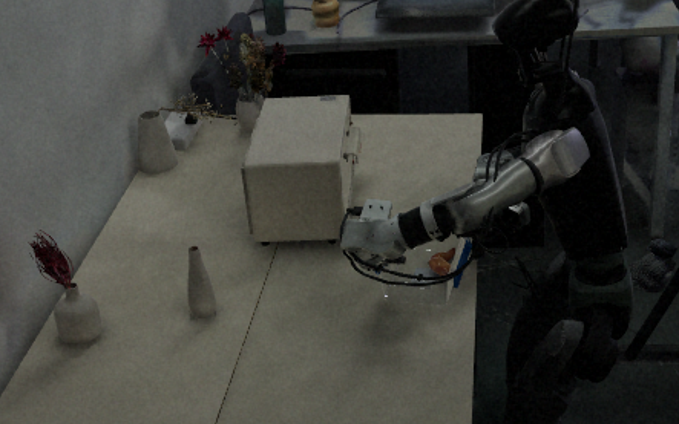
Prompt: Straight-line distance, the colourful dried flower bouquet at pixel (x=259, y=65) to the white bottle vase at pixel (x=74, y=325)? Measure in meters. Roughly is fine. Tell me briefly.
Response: Somewhere around 0.8 m.

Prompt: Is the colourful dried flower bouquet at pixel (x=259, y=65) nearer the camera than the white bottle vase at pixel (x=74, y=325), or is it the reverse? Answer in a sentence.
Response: The white bottle vase is closest.

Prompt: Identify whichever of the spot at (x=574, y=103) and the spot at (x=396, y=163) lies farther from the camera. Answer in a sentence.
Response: My answer is the spot at (x=396, y=163).

